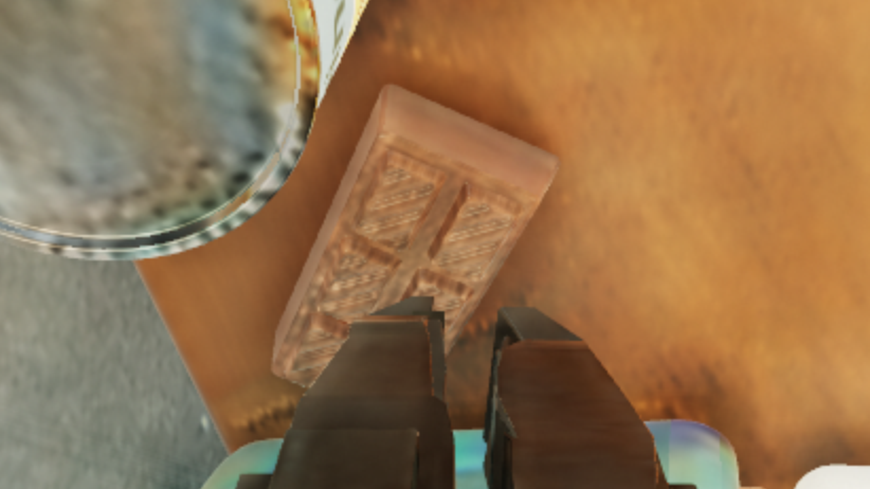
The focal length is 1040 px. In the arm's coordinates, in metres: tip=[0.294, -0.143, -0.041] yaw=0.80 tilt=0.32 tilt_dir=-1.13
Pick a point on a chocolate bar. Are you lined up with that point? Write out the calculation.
Chocolate bar: at (420, 159)
Going straight down, the gripper lands at: (492, 230)
Gap right in the picture ≈ -0.011 m
Gap up in the picture ≈ 0.011 m
Picture right, in the arm's axes = (cos(yaw), sin(yaw)) = (cos(0.80), sin(0.80)) = (0.697, 0.717)
Picture up, in the arm's axes = (-sin(yaw), cos(yaw)) = (-0.717, 0.697)
Move = gap right × picture right + gap up × picture up = -0.011 × (0.697, 0.717) + 0.011 × (-0.717, 0.697) = (-0.016, 0.000) m
Goal = tip + move = (0.294, -0.143) + (-0.016, 0.000) = (0.278, -0.143) m
Length of the move = √((-0.016)² + 0.000²) = 0.016 m
Lined up (within 0.02 m)? 0.016 < 0.02, so yes
